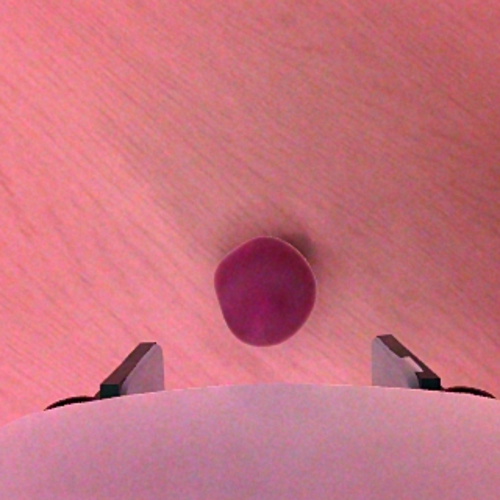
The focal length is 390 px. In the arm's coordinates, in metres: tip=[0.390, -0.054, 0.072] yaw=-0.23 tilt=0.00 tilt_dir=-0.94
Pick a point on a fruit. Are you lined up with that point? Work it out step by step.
Fruit: at (277, 305)
Where the gripper would land: (268, 342)
Error right in the image ≈ 0.005 m
Error up in the image ≈ 0.020 m
Image right, in the arm's axes = (cos(yaw), sin(yaw)) = (cos(-0.23), sin(-0.23)) = (0.974, -0.228)
Image up, in the arm's axes = (-sin(yaw), cos(yaw)) = (0.228, 0.974)
Move = error right · image right + error up · image up = 0.005 · (0.974, -0.228) + 0.020 · (0.228, 0.974) = (0.009, 0.018) m
Target = tip + move = (0.390, -0.054) + (0.009, 0.018) = (0.399, -0.036) m
Distance to move = √(0.009² + 0.018²) = 0.02012 m
Lined up (within 0.02 m)? 0.02012 ≥ 0.02, so no
